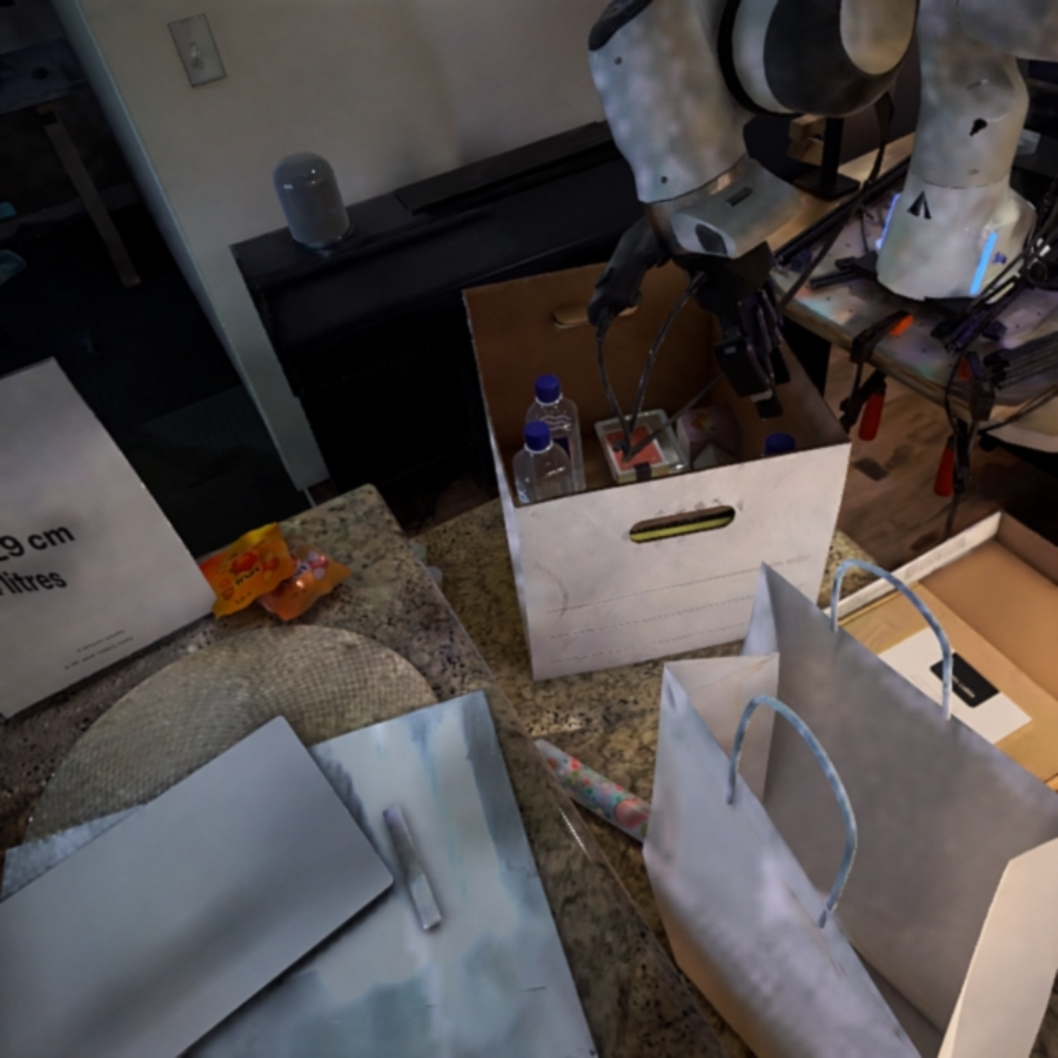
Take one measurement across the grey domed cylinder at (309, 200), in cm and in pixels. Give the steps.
Actual size ~ 12.7 cm
Edge pixels: (282, 210), (339, 191)
Size in pixels = sqrt((339 - 282)**2 + (210 - 191)**2) = 60 px
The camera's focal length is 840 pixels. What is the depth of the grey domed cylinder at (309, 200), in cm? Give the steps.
Distance = focal length * actual size / size in pixels = 840 * 12.7 / 60 = 177.8 cm
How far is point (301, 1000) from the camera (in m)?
0.61
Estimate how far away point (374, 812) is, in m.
0.70
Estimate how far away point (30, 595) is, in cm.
77.8
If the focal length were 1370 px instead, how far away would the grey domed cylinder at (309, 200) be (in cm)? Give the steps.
Distance = focal length * actual size / size in pixels = 1370 * 12.7 / 60 = 290.0 cm
